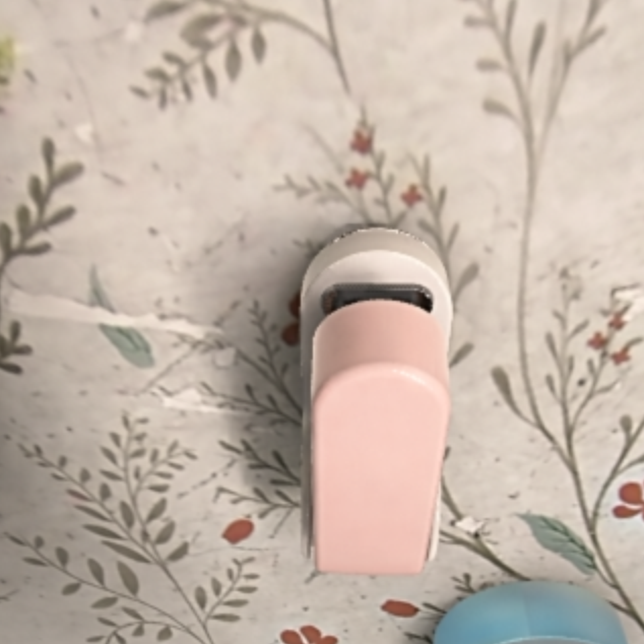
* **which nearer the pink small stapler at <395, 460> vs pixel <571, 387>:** the pink small stapler at <395, 460>
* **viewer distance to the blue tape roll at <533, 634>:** 0.201 m
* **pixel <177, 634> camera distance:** 0.232 m
